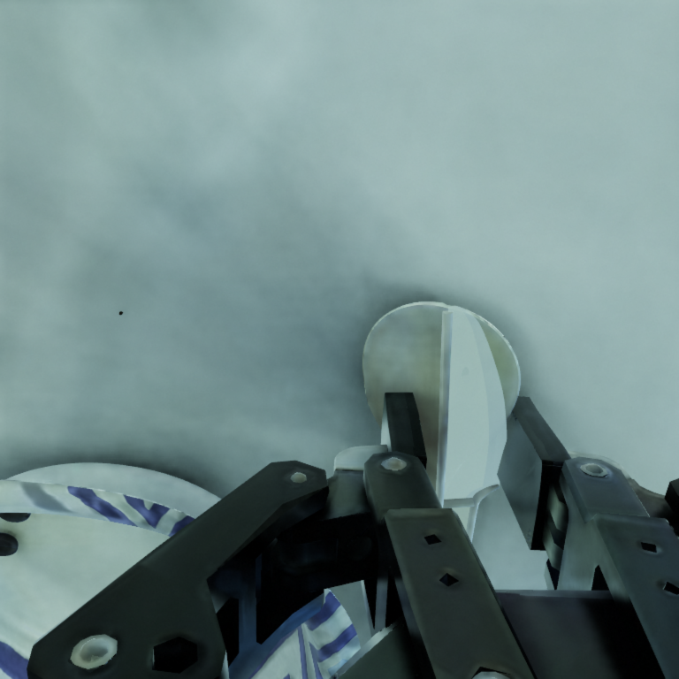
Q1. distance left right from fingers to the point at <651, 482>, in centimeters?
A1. right: 6.2 centimeters

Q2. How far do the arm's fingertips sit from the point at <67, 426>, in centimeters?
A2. 10.6 centimeters

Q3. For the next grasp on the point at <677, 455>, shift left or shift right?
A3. right

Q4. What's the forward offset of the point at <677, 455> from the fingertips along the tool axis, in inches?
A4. 0.4 inches

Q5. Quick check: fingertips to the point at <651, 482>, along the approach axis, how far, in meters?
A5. 0.012 meters

